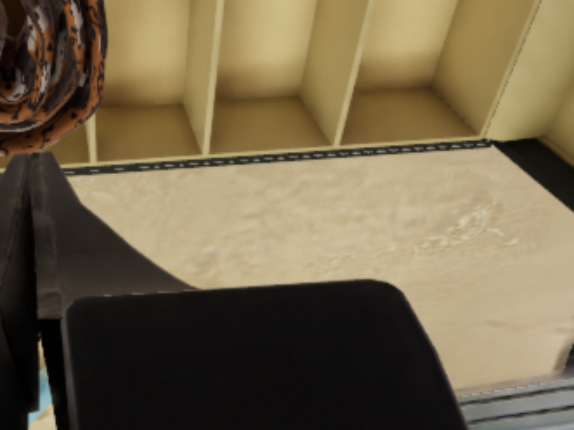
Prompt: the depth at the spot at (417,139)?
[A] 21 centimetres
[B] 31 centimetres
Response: B

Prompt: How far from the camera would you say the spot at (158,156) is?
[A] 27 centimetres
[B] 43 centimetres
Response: A

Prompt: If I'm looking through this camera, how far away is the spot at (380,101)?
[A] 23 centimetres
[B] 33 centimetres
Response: B

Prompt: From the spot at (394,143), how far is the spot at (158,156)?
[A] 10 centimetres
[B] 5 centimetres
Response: A

